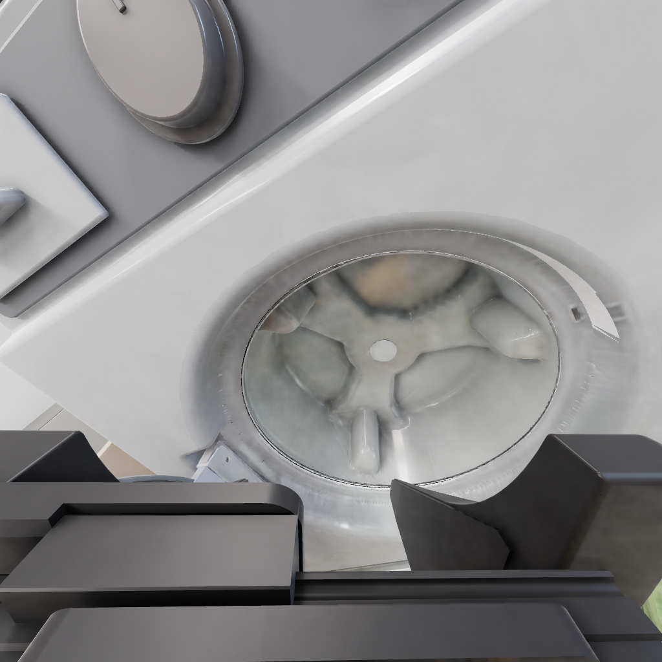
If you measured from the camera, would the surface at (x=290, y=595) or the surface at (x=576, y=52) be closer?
surface at (x=290, y=595)
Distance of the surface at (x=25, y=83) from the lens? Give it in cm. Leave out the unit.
10.3
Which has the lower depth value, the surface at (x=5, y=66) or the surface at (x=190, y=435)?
surface at (x=5, y=66)
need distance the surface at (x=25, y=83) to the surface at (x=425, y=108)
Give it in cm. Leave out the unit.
14.9
